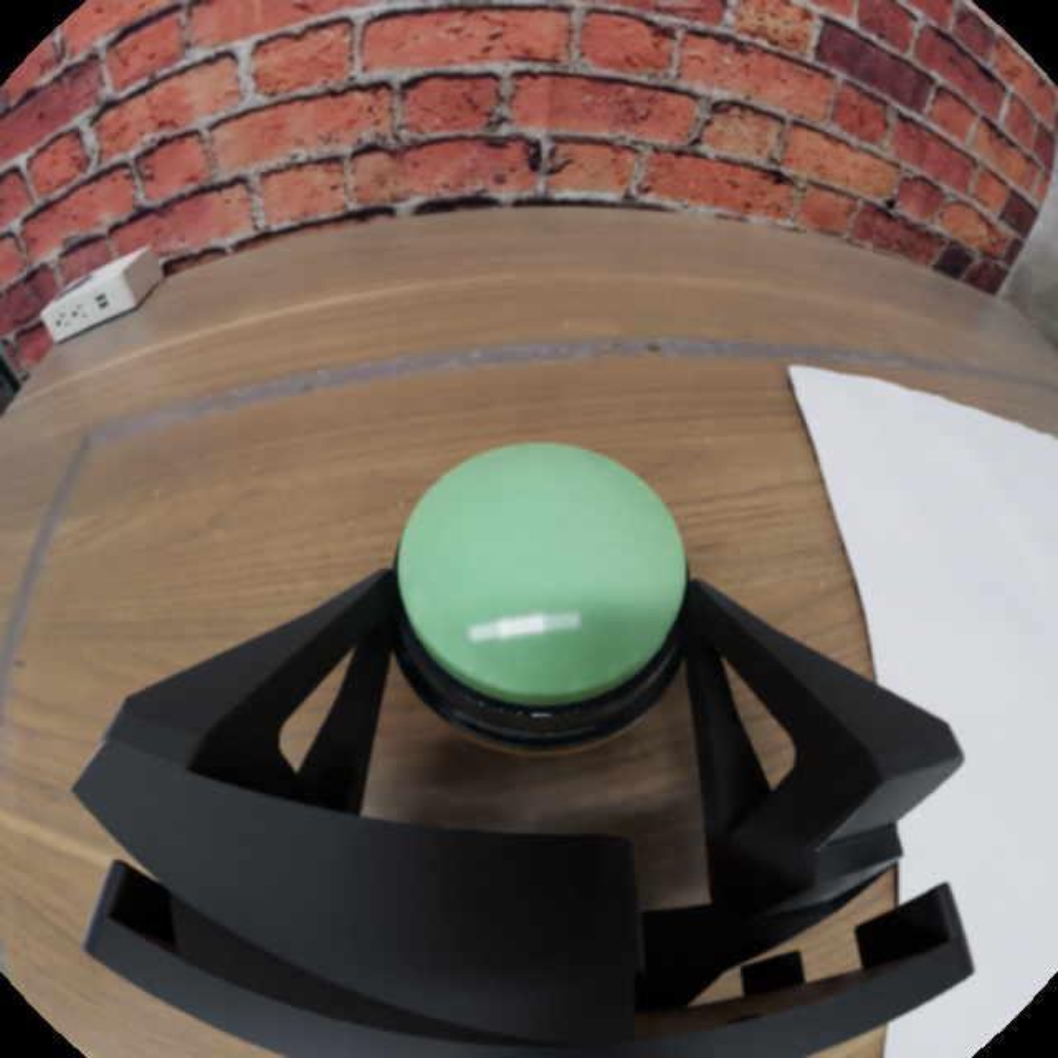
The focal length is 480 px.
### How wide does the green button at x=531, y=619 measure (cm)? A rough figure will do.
Something like 7 cm.

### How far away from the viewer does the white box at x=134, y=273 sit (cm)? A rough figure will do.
31 cm from the camera.

